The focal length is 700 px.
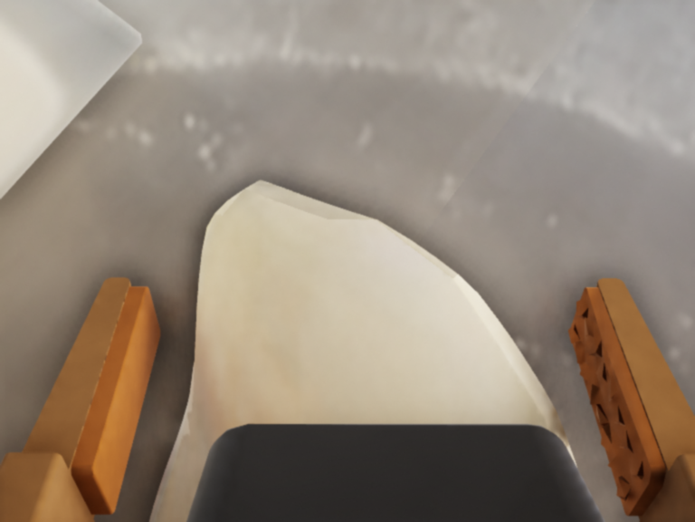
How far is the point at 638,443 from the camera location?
0.312 ft

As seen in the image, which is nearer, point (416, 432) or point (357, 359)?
point (416, 432)

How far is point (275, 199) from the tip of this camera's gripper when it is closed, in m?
0.024

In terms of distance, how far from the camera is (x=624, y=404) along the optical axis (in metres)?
0.100

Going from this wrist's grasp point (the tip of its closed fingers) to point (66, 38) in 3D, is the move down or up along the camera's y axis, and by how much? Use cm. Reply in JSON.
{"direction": "up", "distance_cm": 3.8}

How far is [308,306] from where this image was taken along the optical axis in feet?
0.354

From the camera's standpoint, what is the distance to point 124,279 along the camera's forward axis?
11.7cm

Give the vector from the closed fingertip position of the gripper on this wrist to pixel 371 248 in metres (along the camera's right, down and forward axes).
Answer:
(0.001, -0.010, -0.009)

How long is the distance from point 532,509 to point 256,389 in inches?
2.93

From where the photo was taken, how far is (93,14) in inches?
3.74

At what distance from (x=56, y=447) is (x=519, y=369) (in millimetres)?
68

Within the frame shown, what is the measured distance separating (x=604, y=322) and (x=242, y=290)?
0.058m

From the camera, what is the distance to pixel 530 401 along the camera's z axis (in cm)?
10.5

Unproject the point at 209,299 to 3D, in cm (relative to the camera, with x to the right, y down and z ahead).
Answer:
(-2.3, 0.6, 11.7)

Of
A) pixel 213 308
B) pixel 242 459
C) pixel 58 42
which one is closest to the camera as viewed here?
pixel 242 459

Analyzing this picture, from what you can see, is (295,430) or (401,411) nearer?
(295,430)

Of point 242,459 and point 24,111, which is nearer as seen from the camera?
point 242,459

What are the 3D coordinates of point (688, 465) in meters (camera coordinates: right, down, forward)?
(0.042, 0.025, 0.087)

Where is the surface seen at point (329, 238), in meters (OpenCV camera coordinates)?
(-0.003, -0.004, 0.113)

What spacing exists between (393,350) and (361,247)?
18mm

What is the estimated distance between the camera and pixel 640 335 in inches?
4.24

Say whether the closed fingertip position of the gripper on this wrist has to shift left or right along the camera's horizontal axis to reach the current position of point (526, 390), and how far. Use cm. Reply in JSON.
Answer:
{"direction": "right", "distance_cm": 2.4}

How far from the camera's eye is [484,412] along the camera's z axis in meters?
0.101

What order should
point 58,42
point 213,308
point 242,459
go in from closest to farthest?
point 242,459 → point 58,42 → point 213,308

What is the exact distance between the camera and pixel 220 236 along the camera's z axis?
120 millimetres
